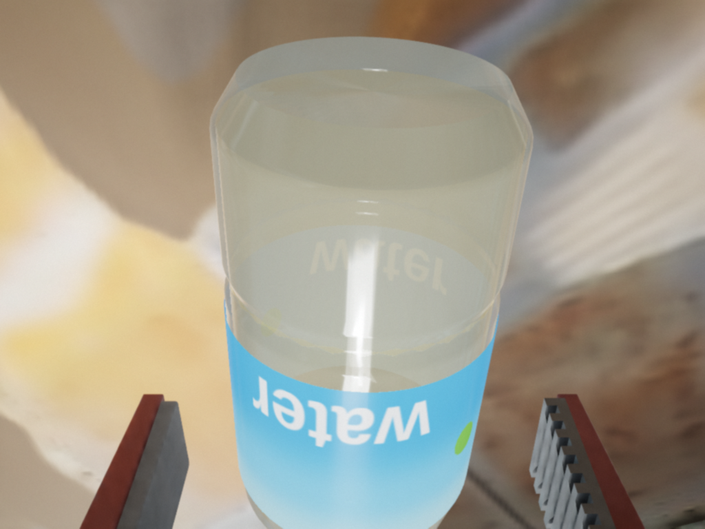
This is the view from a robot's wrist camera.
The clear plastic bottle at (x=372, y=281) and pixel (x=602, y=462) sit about 0.05m from each other.
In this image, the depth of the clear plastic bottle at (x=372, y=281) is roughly 0.10m.
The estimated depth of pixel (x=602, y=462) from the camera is 0.11m.
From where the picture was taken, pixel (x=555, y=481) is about 0.12m away.
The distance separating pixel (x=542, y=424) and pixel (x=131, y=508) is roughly 0.08m.
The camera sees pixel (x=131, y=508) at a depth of 0.11m.
